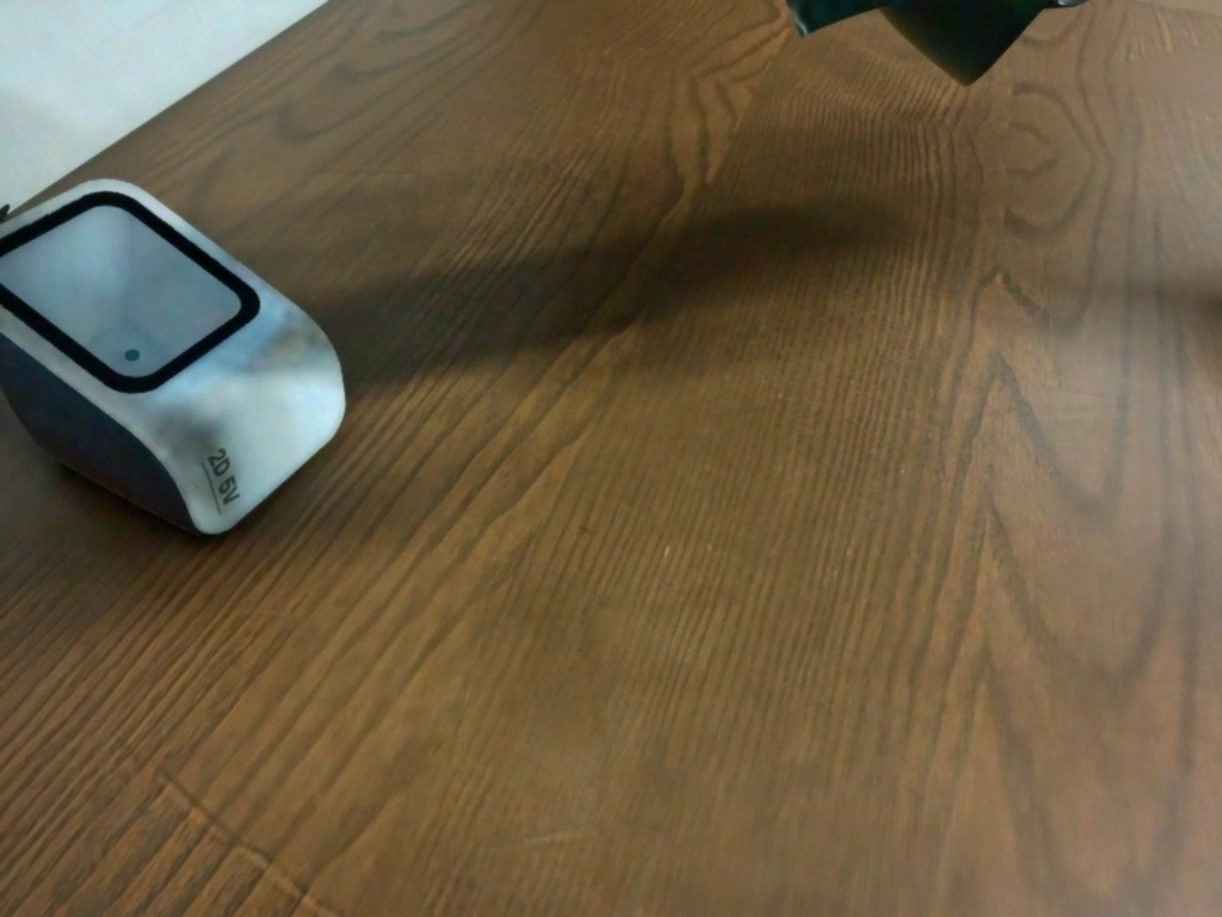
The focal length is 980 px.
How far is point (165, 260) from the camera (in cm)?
40.4
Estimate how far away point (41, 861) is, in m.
0.30
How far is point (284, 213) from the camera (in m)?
0.56
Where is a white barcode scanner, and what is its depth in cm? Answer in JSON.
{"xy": [130, 399], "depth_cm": 35.5}
